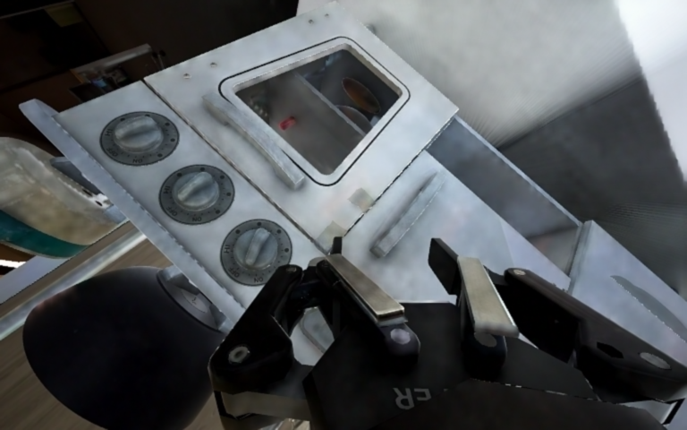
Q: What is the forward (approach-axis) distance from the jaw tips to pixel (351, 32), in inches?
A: around 9.2 in
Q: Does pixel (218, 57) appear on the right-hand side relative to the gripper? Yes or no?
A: no
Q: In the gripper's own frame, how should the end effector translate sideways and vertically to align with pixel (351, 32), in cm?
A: left 2.3 cm, then up 23.0 cm
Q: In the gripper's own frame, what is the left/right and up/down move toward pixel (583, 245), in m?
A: right 0.288 m, then down 0.053 m
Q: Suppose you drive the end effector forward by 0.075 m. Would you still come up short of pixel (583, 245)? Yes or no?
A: yes
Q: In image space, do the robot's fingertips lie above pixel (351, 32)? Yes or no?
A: no
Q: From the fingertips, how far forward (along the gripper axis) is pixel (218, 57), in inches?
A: around 5.3 in
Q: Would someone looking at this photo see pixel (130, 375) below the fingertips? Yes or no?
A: yes
